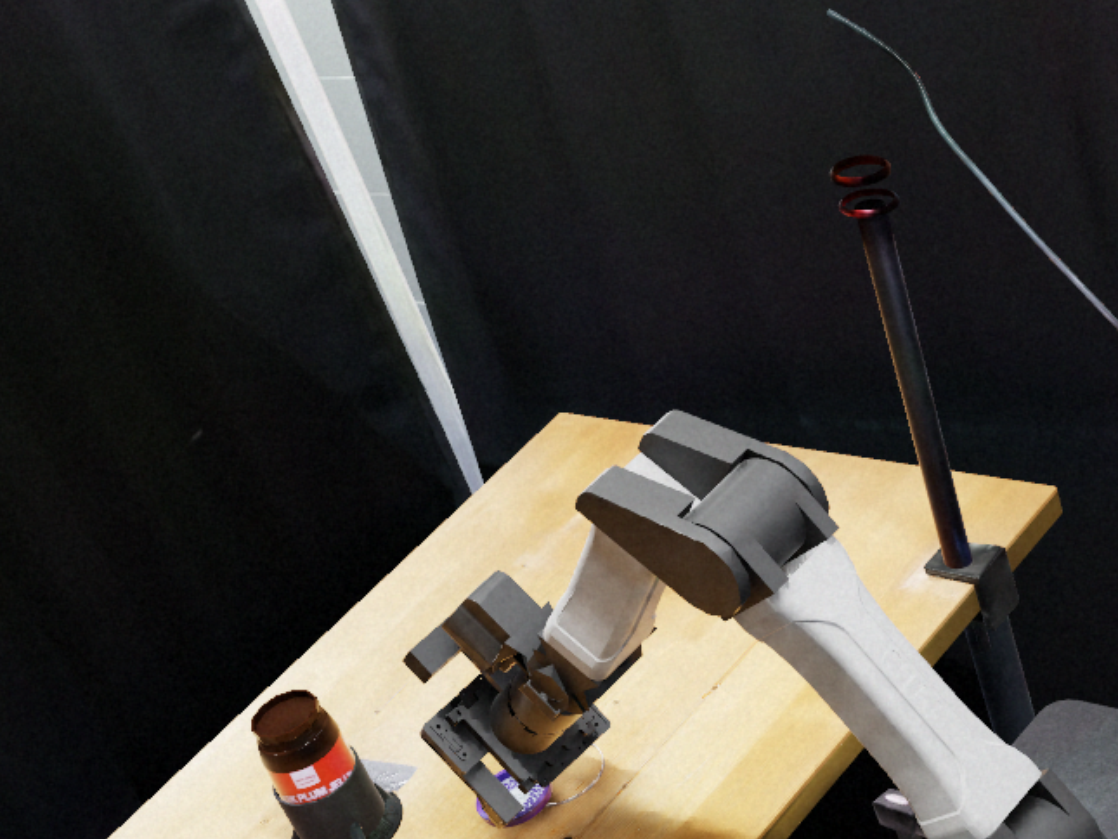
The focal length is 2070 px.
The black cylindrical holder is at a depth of 1.73 m.
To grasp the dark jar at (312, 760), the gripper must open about 0.07 m.
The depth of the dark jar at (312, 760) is 1.70 m.
